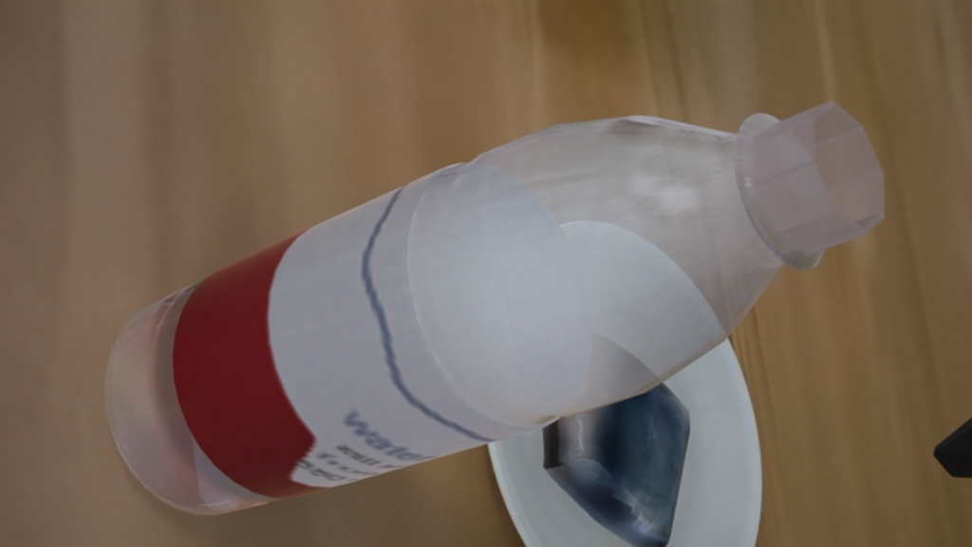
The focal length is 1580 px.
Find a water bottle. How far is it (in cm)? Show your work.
Pixel: (389, 378)
Endpoints: (450, 165), (540, 428)
Size in pixels = √((540 - 450)² + (428 - 165)²) = 278 px
Real size ≈ 6.2 cm
Depth = focal length · real size / size in pixels = 1580 · 6.2 / 278 = 35.2 cm
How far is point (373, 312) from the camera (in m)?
0.35
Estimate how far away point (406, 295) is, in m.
0.34
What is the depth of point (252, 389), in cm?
37.5
